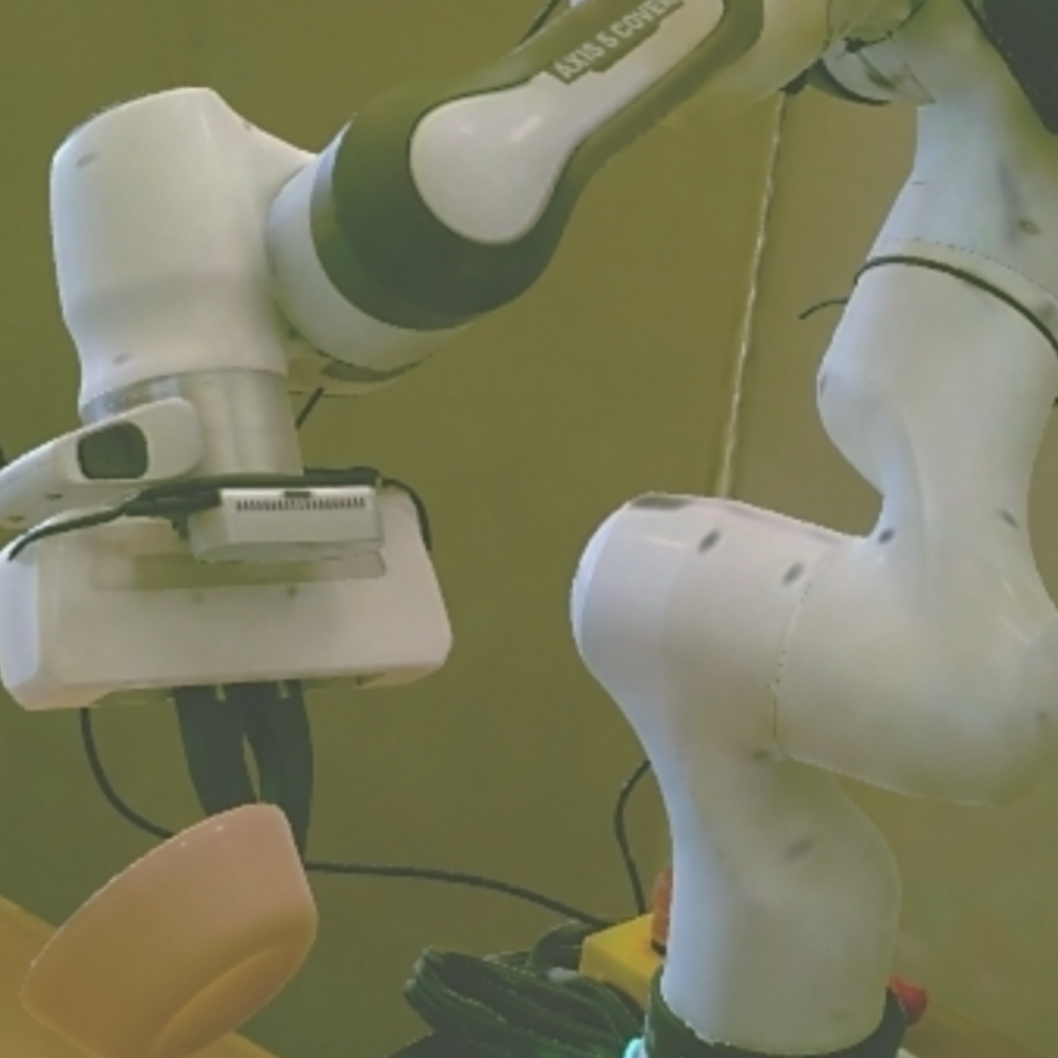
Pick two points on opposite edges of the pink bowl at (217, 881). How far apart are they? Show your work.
Real size ≈ 11.5 cm
Opposite edges: (65, 1035), (299, 859)
Size in pixels = √((299 − 65)² + (1035 − 859)²) = 293 px
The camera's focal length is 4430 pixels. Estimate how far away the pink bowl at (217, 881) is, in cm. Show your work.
Depth = focal length × real size ÷ size in pixels = 4430 × 11.5 ÷ 293 = 173.9 cm
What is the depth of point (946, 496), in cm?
207.1
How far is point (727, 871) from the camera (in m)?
2.113
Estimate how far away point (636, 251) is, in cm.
264.5
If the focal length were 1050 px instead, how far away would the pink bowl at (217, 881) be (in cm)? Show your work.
Depth = focal length × real size ÷ size in pixels = 1050 × 11.5 ÷ 293 = 41.2 cm
